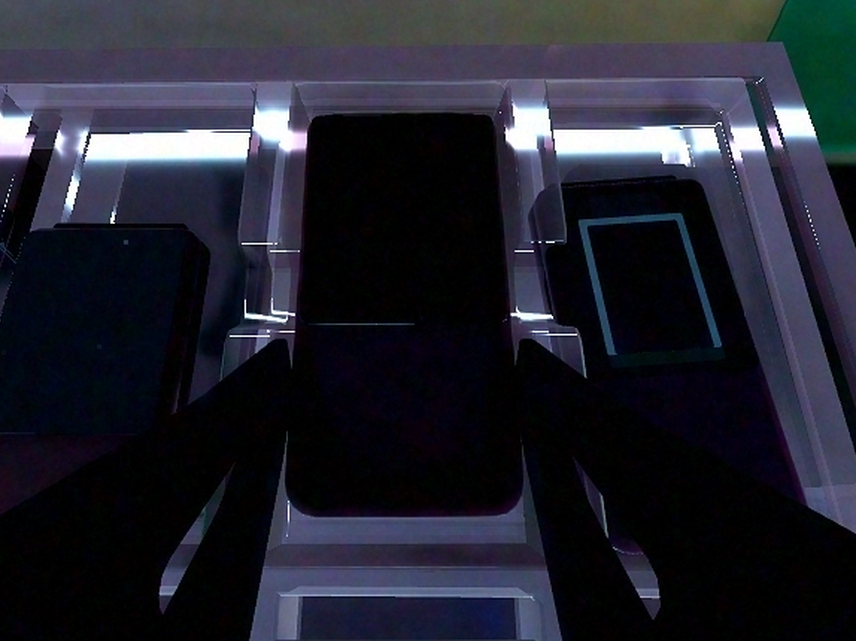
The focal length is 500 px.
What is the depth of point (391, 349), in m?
0.119
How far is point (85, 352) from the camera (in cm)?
14.0
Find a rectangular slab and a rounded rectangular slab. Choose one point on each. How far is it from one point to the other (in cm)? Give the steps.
Rectangular slab: pixel (398, 182), depth ≈ 13.1 cm
Rounded rectangular slab: pixel (430, 450), depth ≈ 11.1 cm
Offset across the image ≈ 6.3 cm
Depth offset = 13.1 − 11.1 = 2.0 cm
Straight-line distance = √(offset across the image² + depth offset²) = √(6.3² + 2.0²) = 6.6 cm
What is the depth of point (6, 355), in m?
0.139
